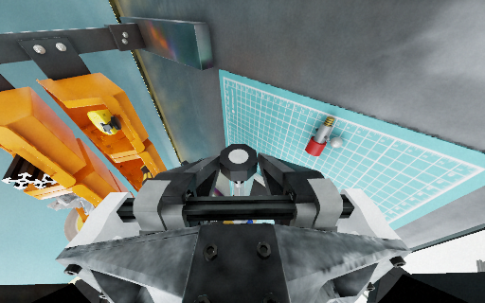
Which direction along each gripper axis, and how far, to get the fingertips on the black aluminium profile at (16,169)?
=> 10.7 in left, then 0.9 in down, then 0.4 in forward.
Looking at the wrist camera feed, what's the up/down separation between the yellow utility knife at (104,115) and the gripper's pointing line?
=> 1.1 in up.
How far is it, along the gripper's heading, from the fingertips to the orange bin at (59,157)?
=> 1.6 in.
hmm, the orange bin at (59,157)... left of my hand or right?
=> Left.
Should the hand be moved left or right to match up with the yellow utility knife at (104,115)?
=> Left.
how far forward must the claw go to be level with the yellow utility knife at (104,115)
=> 2.6 in.
